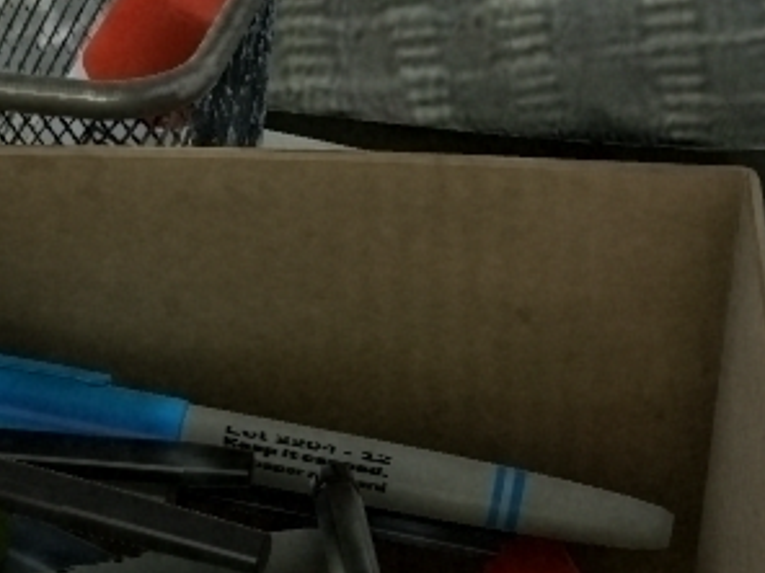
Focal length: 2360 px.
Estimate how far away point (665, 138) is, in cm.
141.9
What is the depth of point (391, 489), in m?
0.393
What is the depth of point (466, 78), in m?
1.432
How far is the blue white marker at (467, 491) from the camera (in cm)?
39.3
